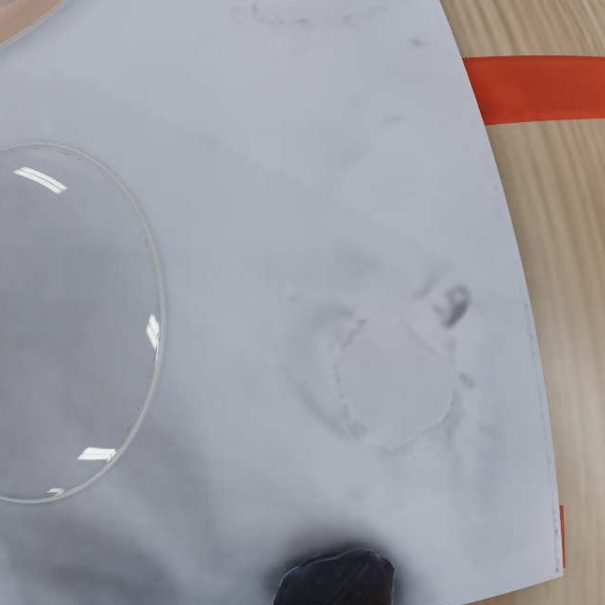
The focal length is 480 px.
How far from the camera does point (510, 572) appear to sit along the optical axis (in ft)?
0.321

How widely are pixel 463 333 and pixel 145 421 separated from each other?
75 millimetres

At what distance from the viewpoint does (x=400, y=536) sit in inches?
3.96

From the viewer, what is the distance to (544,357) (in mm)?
103

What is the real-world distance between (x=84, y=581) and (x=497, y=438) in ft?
0.367

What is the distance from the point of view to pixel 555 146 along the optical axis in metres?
0.107

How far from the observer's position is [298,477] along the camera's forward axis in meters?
0.103

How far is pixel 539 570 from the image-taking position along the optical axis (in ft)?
0.319

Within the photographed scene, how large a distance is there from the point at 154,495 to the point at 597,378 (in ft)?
0.365

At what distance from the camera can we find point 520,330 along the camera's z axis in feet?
0.334

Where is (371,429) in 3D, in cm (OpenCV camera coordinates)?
(1.5, 2.8, 10.3)

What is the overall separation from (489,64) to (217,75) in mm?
69

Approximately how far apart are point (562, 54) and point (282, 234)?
9.2 cm

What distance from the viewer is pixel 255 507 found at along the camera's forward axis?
10.3cm

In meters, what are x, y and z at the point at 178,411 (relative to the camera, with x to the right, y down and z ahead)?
(-0.028, 0.024, 0.106)

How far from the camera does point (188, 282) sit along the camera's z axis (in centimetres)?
10.7

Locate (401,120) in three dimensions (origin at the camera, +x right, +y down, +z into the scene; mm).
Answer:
(23, -43, 107)

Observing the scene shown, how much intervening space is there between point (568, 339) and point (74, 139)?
0.133 meters
